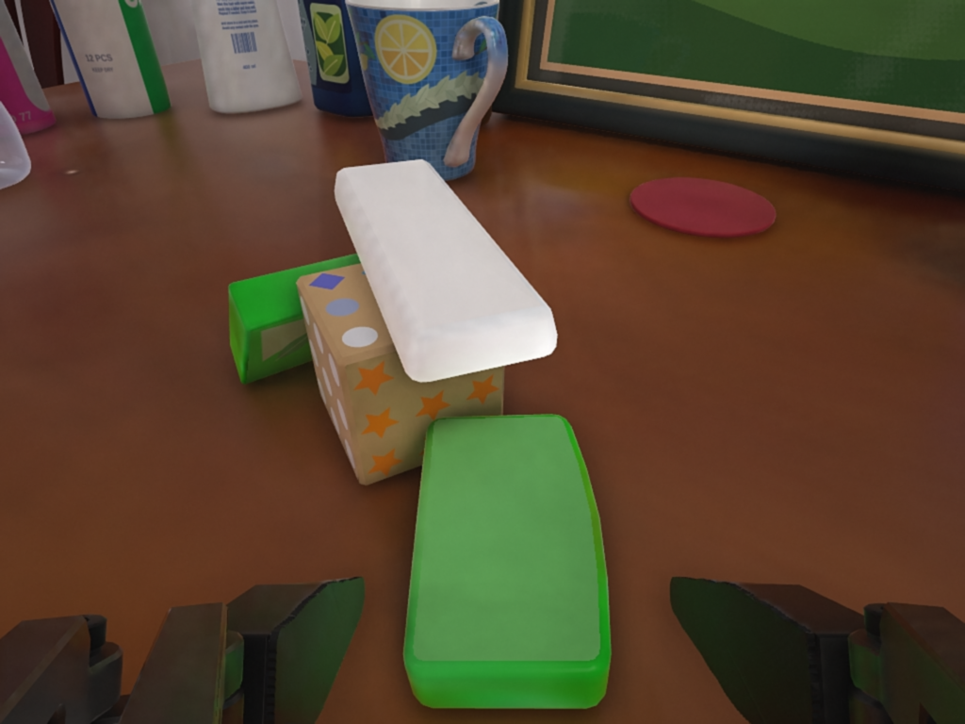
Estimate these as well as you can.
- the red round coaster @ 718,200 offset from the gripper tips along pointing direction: 0.214m
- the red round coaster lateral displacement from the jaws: Right by 0.143m
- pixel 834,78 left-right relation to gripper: Right
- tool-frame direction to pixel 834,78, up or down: Up
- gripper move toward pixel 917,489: Right by 0.135m, up by 0.018m, forward by 0.052m
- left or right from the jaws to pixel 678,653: Right
